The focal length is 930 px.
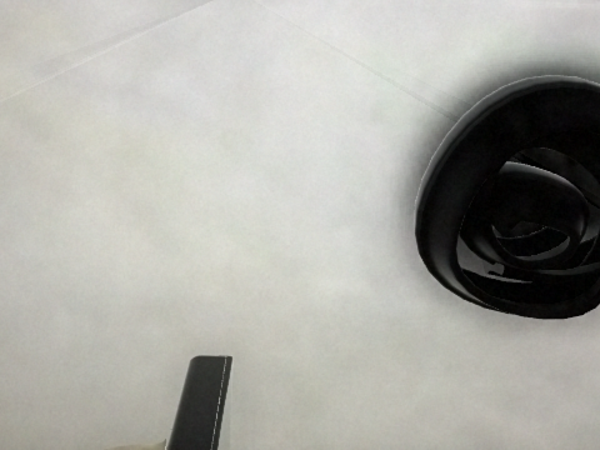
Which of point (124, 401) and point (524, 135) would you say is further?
point (124, 401)

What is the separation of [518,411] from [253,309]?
0.217 ft

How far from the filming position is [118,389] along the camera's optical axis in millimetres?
207

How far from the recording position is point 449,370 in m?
0.206

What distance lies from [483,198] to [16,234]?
0.093m

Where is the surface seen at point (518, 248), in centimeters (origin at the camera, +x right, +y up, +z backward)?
(4.4, -0.5, -18.6)

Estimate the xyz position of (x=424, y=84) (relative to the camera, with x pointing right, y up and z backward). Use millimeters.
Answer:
(23, 26, -174)

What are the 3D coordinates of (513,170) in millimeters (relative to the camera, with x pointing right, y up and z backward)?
(39, 10, -168)

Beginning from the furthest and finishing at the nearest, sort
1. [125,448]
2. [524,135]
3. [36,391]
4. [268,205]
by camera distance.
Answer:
[36,391], [268,205], [524,135], [125,448]

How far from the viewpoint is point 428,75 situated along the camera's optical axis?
17.3 cm

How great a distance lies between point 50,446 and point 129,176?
2.88 inches

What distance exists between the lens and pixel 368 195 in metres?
0.185

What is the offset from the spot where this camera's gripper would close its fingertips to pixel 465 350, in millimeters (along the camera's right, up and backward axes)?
(11, 1, -33)

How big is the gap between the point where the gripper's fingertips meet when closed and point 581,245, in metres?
0.044

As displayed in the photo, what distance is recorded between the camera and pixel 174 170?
182 mm

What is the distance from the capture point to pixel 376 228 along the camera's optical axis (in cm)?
18.9

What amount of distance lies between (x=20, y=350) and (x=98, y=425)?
26mm

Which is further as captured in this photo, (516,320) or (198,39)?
(516,320)

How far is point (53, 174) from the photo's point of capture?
182mm

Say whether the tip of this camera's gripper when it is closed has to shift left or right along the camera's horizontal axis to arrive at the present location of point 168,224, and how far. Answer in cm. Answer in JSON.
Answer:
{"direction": "left", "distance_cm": 5.2}

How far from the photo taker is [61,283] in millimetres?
194

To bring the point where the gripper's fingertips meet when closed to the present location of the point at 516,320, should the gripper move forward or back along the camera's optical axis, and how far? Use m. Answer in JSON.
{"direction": "forward", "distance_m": 0.030}

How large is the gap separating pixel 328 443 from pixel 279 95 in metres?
0.086

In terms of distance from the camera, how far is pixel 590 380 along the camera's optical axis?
0.208 m

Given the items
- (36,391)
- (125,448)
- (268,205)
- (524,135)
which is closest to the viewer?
(125,448)

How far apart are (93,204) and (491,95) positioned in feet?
0.263

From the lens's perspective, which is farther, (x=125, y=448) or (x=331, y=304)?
(x=331, y=304)
